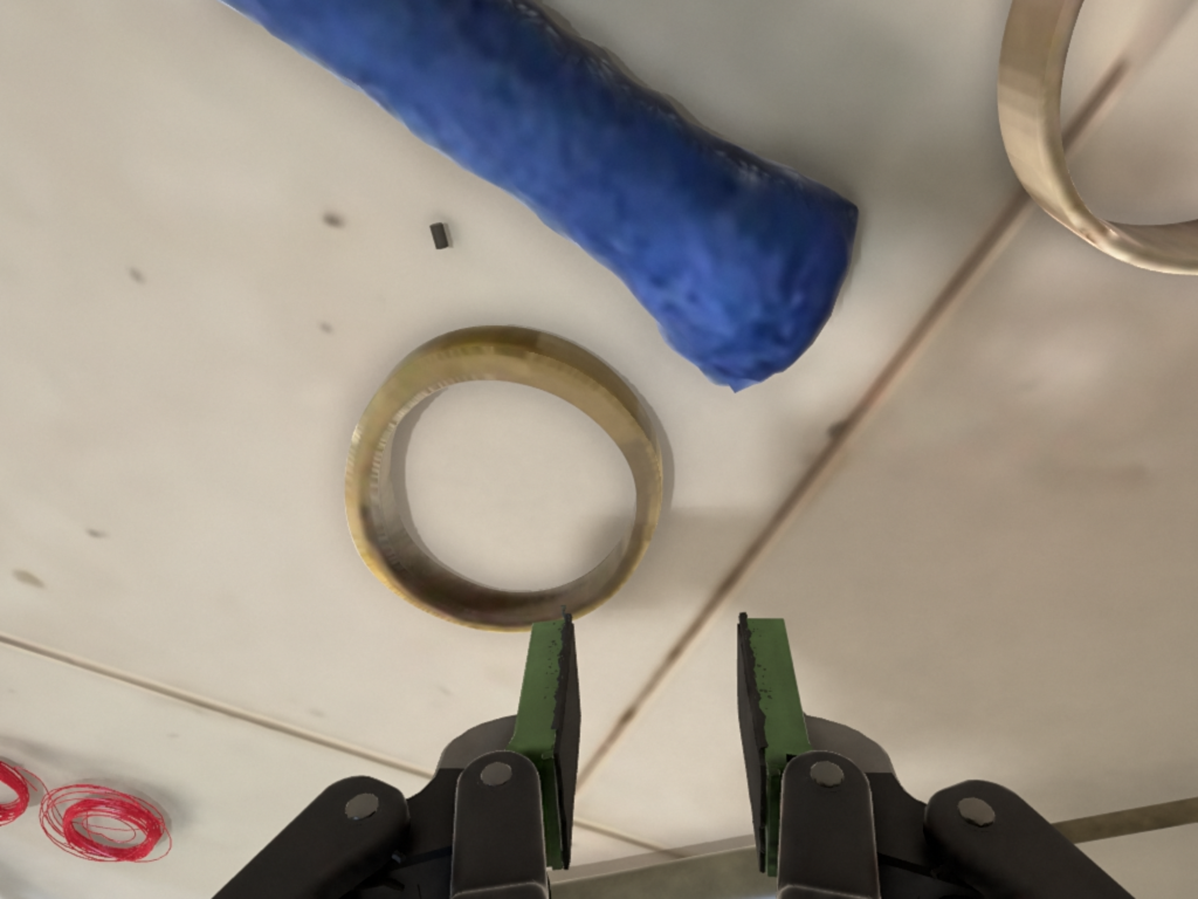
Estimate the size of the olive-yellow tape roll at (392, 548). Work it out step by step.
Physical span ≈ 8.0 cm
Edge pixels: (363, 410), (645, 550)
Span in pixels = √((645 - 363)² + (550 - 410)²) = 315 px
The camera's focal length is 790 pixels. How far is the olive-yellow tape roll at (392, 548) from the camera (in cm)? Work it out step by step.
Depth = focal length · physical span / span in pixels = 790 · 8.0 / 315 = 20.1 cm
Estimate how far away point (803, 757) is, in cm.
11.3
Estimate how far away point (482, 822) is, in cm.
10.5
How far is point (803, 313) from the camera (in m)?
0.143
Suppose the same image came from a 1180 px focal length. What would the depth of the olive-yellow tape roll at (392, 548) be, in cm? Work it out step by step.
Depth = focal length · physical span / span in pixels = 1180 · 8.0 / 315 = 30.0 cm
